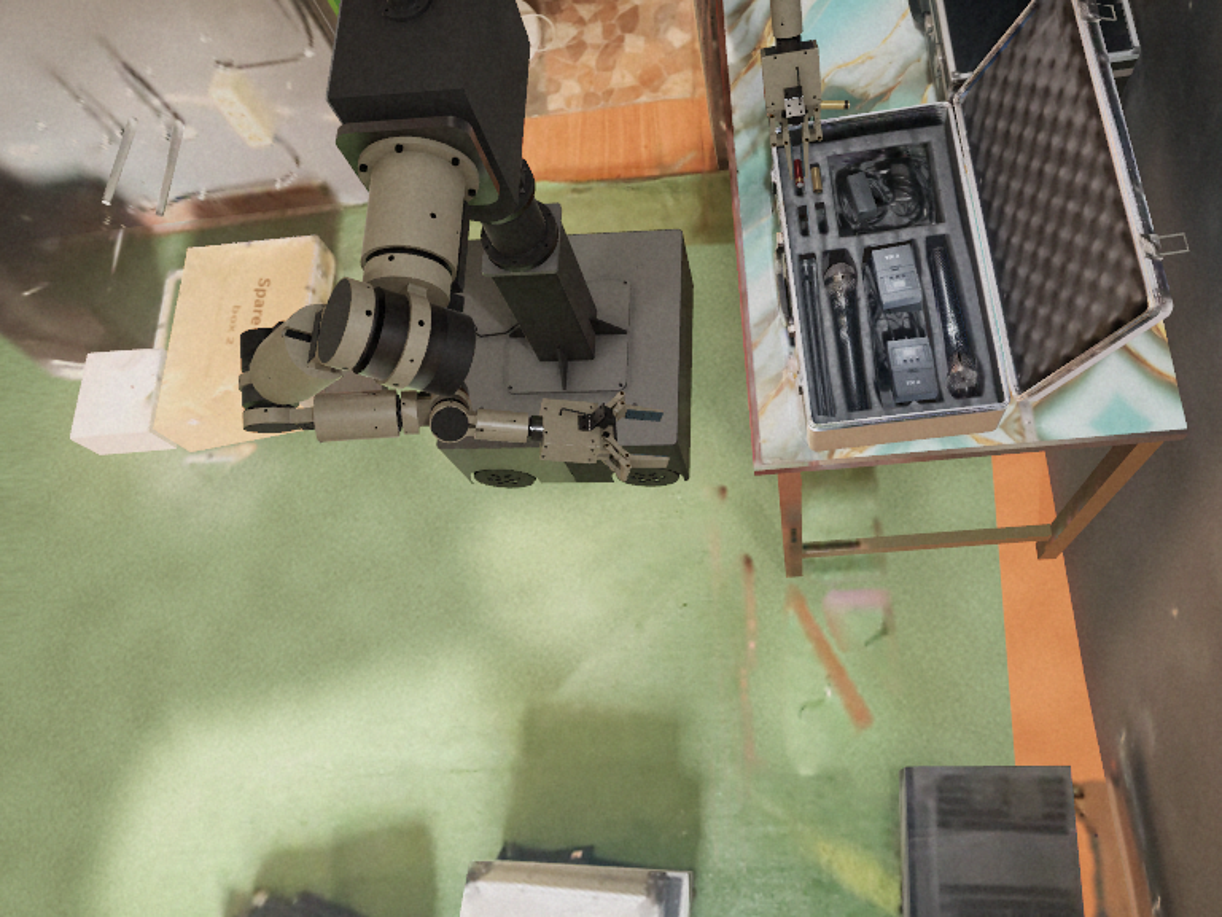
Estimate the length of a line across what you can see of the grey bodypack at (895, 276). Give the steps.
Physical size ≈ 9.2 cm
Opposite edges: (890, 248), (902, 305)
Size in the image = √((902 - 890)² + (305 - 248)²) = 58 px
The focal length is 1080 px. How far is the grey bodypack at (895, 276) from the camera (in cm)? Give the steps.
Depth = focal length · physical size / size in the image = 1080 · 9.2 / 58 = 171.3 cm
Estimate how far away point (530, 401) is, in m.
2.245
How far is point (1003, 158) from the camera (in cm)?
151.8
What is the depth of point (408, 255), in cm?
129.7
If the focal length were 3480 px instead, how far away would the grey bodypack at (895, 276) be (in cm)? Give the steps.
Depth = focal length · physical size / size in the image = 3480 · 9.2 / 58 = 552.0 cm
